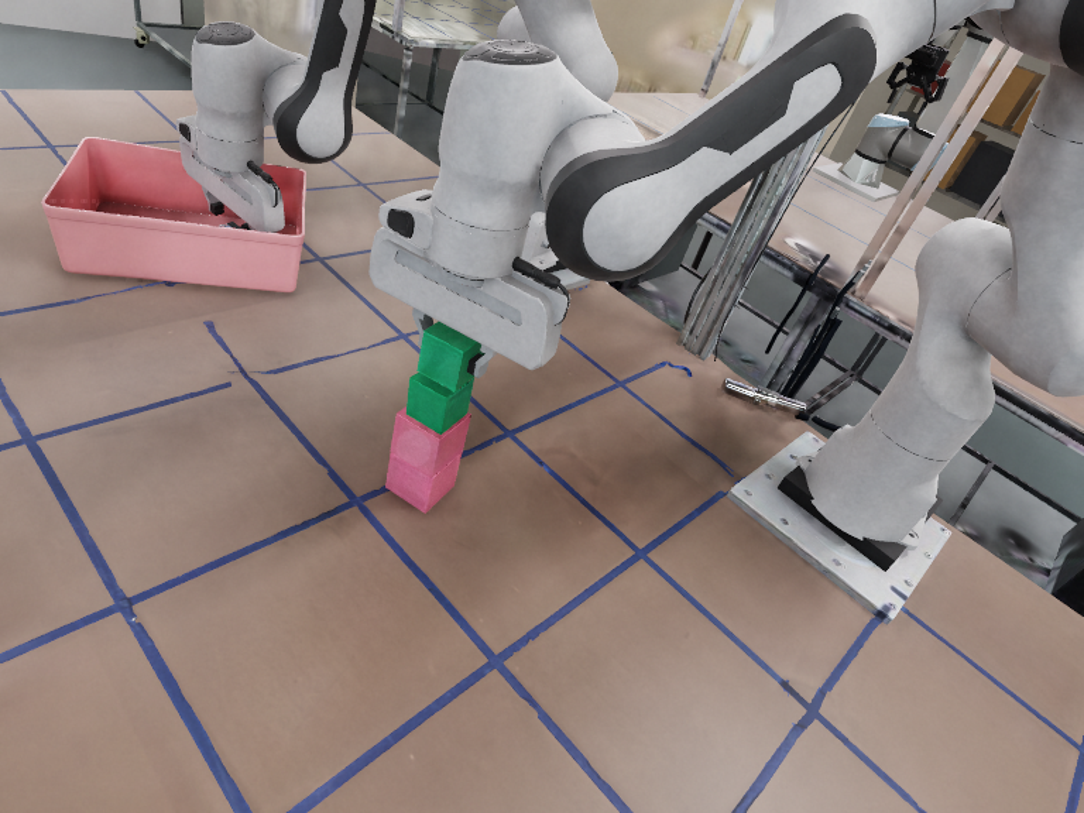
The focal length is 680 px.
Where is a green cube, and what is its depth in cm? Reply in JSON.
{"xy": [452, 407], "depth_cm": 70.1}
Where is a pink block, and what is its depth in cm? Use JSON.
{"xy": [424, 446], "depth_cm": 72.1}
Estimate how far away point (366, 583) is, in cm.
68.8
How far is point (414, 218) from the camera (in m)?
0.59
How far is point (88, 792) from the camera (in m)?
0.50
